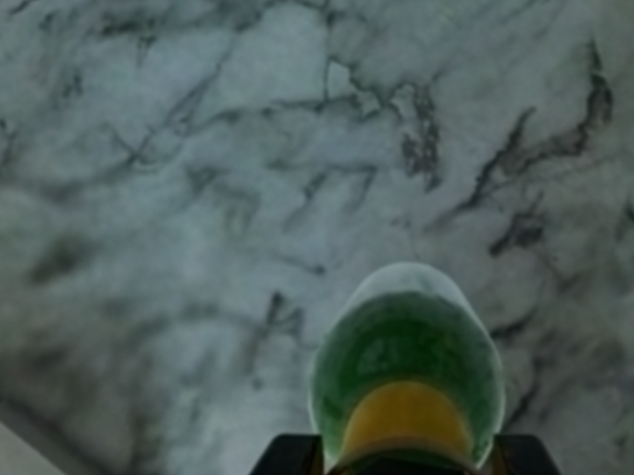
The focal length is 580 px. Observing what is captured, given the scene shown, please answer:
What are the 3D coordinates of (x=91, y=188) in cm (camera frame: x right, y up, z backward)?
(-10.6, 2.5, -29.9)

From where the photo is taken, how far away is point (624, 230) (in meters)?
0.261

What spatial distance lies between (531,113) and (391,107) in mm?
69

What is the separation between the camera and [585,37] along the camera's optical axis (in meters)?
0.262

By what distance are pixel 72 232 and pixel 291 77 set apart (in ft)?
0.421

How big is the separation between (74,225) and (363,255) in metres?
0.140

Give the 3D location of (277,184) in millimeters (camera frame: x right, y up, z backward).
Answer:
(-18, 26, -286)

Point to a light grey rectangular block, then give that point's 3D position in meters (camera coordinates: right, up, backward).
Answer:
(16,440), at (-0.128, -0.088, -0.286)

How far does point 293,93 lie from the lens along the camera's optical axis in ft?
0.931

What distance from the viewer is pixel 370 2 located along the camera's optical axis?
278 mm

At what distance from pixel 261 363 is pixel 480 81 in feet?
0.567

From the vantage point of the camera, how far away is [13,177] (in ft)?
0.999

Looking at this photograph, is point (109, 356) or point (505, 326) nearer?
point (505, 326)

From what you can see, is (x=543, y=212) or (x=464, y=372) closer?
(x=464, y=372)

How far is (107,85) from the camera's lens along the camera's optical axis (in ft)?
0.976

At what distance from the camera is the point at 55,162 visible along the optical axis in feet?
0.989

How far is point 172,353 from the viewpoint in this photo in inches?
11.58

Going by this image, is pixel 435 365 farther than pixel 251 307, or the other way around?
pixel 251 307
